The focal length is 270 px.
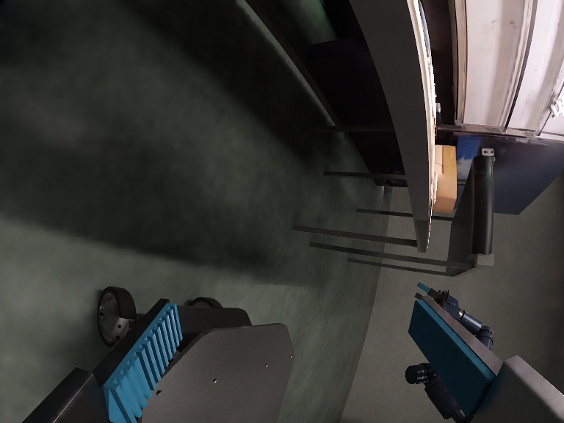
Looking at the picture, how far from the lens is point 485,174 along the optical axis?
950mm

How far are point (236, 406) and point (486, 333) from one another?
31.03 inches

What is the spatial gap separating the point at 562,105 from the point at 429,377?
1.280 m

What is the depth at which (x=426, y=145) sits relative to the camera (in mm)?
301

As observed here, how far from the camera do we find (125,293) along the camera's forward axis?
56.9cm

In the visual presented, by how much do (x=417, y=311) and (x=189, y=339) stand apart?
0.622 m

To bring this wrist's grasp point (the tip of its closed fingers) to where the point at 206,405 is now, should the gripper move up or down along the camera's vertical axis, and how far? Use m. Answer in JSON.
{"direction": "down", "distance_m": 0.354}

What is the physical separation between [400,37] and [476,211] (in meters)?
1.097

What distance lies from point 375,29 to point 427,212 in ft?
1.645

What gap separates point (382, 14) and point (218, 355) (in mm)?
561

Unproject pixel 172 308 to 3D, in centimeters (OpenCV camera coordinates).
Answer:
(-4.0, 3.5, 8.8)

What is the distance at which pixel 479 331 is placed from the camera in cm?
67.5

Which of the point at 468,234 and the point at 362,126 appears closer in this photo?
the point at 468,234

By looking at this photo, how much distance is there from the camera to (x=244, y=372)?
0.536 metres

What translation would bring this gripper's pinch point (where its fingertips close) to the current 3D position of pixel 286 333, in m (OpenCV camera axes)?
(0.007, 0.296, 0.597)

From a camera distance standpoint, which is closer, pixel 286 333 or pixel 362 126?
pixel 286 333

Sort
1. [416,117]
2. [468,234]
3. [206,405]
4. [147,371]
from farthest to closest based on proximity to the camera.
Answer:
[468,234] → [206,405] → [416,117] → [147,371]

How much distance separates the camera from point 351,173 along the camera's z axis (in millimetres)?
1700

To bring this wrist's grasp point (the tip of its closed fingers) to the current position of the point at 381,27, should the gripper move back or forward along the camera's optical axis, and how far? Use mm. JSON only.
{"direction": "forward", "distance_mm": 66}

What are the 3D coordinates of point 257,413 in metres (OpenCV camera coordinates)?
(-0.068, 0.561, 0.598)

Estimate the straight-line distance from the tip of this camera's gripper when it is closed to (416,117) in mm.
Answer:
258

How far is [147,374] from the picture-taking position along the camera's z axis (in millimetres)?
62

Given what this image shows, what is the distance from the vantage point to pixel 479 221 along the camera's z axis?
92.4cm

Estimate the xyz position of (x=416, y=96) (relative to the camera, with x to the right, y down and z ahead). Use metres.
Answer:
(0.131, -0.112, 0.223)

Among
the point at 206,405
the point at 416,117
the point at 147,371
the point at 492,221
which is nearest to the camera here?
the point at 147,371

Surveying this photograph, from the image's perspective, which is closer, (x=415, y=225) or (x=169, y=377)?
(x=169, y=377)

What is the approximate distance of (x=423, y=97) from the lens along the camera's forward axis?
0.722ft
